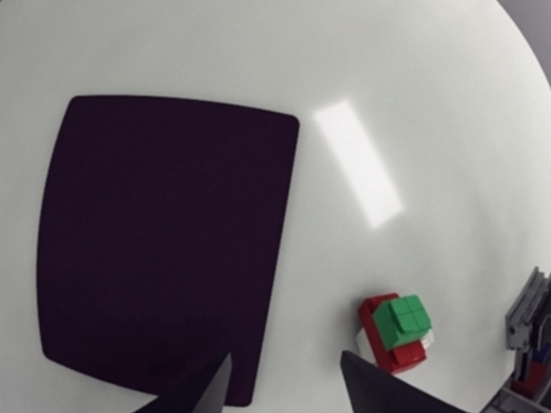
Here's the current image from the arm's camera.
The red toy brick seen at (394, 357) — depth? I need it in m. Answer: 0.133 metres
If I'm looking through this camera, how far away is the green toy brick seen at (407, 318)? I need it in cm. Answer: 13.7 centimetres
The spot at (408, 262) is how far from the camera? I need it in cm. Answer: 20.1 centimetres
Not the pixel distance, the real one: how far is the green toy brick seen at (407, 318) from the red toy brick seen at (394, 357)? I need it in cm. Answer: 2.9 centimetres
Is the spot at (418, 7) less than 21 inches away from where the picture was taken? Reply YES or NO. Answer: YES
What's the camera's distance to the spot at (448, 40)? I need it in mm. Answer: 246 millimetres
